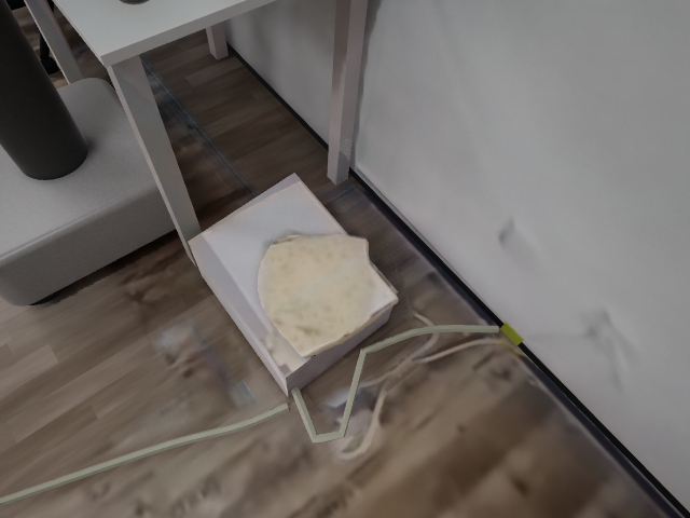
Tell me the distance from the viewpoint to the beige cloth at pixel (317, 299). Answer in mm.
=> 1109
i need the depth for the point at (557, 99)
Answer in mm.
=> 835
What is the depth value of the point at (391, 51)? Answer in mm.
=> 1115
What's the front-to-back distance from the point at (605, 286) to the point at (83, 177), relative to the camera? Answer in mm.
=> 233
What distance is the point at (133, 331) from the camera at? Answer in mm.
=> 1286
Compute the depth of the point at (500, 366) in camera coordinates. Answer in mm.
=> 1307
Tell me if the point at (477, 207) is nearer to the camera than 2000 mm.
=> yes
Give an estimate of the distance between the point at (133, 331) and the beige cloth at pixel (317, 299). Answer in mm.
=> 546
